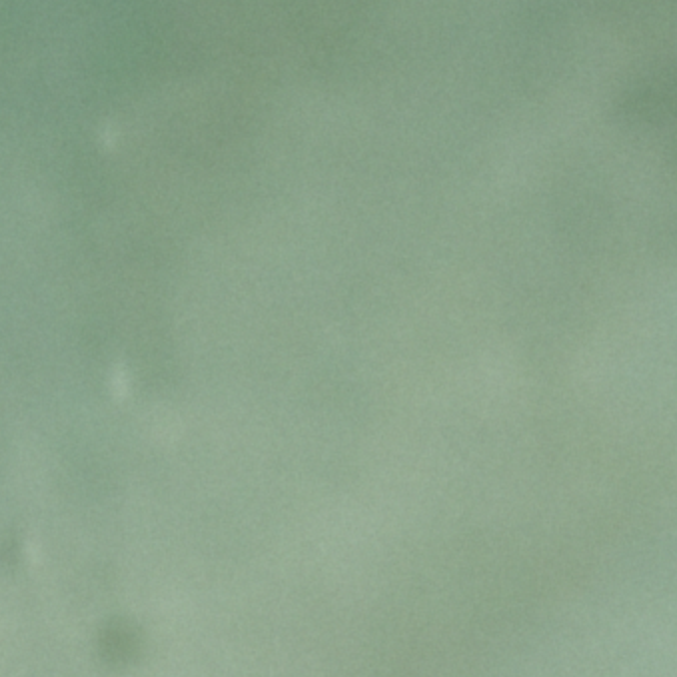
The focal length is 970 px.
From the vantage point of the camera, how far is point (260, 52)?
13.8 centimetres

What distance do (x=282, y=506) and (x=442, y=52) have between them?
67mm

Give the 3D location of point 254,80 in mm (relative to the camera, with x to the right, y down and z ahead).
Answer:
(-12, -37, 139)

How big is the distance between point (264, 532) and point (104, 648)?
34mm

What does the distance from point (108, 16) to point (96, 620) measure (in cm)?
9.3

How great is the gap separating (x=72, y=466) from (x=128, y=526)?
13mm

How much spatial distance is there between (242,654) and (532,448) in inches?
2.11

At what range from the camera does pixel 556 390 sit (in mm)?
133

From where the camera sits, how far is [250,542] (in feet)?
0.473

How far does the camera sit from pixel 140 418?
14.6cm

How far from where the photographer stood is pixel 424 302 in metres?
0.136

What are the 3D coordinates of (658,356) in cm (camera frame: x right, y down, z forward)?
(4.1, 0.2, 13.0)

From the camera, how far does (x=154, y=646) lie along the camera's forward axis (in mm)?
149

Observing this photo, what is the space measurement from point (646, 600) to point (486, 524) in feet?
0.074

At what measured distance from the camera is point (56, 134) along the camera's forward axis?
14.6 cm

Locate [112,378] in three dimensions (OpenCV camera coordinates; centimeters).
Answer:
(-3.5, 0.6, 14.7)

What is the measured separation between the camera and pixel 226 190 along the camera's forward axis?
0.141 meters

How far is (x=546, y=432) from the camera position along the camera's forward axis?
13.4cm
